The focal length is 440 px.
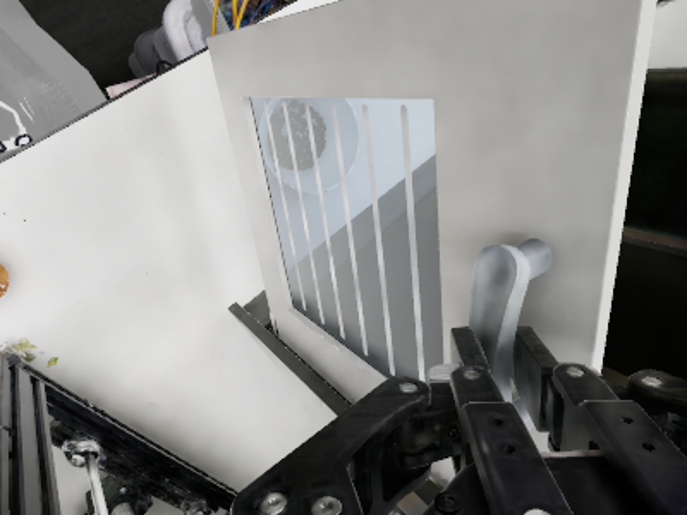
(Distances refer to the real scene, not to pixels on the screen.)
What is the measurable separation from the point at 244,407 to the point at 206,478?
0.088 metres

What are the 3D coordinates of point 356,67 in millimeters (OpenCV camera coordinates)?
(8, -92, 215)

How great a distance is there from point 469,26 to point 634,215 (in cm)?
71.3

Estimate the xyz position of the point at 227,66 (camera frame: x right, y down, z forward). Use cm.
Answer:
(-8.4, -14.4, 34.7)

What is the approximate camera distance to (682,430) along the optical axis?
10.6 cm

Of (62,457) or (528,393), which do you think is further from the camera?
(62,457)

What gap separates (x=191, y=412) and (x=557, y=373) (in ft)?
1.677

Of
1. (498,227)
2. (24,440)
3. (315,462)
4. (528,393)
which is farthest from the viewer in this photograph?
(24,440)

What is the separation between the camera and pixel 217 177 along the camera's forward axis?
48.2 cm

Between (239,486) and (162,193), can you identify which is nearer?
(162,193)

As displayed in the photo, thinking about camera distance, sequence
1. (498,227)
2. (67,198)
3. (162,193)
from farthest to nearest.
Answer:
(162,193), (67,198), (498,227)

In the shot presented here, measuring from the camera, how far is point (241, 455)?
0.599 m

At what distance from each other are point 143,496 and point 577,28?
1.865 feet

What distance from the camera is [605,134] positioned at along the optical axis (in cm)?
12.3

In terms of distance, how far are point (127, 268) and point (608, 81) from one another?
0.449 meters

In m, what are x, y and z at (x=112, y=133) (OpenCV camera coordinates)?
(-0.202, -0.111, 0.422)

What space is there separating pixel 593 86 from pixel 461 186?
65 mm

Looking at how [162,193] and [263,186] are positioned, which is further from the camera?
[162,193]

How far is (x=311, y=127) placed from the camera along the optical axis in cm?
28.4

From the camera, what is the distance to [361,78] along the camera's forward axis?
0.701 ft

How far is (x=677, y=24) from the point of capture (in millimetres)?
631

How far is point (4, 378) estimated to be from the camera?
368mm

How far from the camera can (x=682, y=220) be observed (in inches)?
24.95
